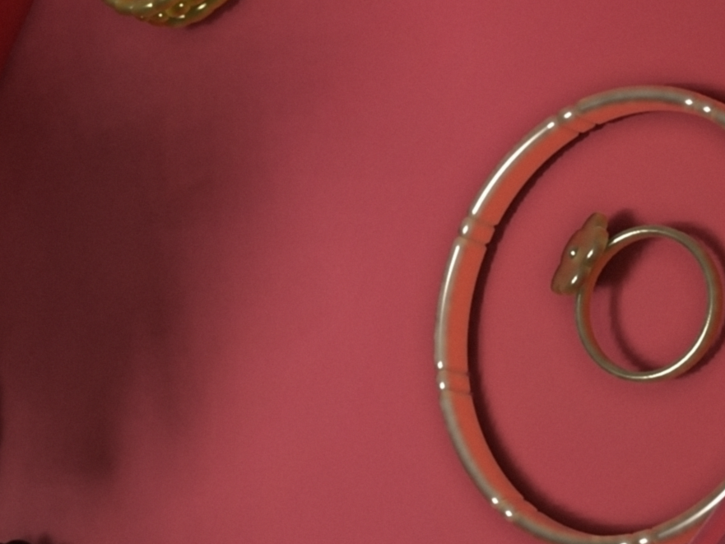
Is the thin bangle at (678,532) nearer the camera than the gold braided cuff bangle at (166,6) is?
yes

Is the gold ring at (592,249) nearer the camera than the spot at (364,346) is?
yes

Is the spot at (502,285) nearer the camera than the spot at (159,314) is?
yes

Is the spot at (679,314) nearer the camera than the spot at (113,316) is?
yes

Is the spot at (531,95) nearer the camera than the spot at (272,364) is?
yes

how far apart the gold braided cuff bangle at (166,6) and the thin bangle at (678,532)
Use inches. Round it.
6

